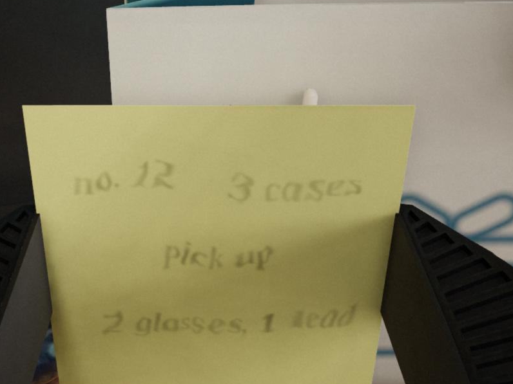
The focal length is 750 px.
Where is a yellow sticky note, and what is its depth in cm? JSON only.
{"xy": [163, 296], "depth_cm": 16.8}
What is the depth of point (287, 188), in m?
0.153
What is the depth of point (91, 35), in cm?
37.5
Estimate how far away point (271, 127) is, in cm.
14.6
